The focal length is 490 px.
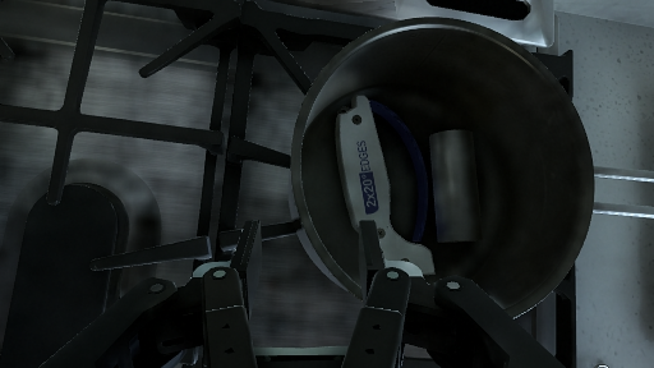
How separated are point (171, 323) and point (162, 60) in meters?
0.25

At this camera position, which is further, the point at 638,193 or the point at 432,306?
the point at 638,193

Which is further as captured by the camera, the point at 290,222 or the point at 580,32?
the point at 580,32

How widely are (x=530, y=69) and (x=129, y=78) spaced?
0.32 metres

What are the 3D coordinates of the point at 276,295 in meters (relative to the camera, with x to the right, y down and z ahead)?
(-0.043, 0.094, 0.415)

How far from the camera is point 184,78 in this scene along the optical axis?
0.43 metres

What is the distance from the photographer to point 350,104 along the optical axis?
364 millimetres

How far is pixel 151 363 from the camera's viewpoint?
15.3 cm

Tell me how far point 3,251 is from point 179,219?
135mm

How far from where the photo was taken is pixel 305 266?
423mm

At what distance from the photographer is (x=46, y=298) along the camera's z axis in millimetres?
355

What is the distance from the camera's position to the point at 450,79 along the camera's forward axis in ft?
1.11

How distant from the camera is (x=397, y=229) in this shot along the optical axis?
0.36 meters

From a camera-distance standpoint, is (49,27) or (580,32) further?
(580,32)

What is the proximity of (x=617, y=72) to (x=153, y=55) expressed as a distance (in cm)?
43.1

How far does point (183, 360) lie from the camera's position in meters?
0.32

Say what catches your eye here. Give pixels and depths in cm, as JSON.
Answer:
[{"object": "metal cylinder", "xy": [463, 185], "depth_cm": 34.0}, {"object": "knife sharpener", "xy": [350, 129], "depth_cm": 35.0}]

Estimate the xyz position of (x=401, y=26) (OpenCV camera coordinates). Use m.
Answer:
(0.042, -0.088, 0.273)
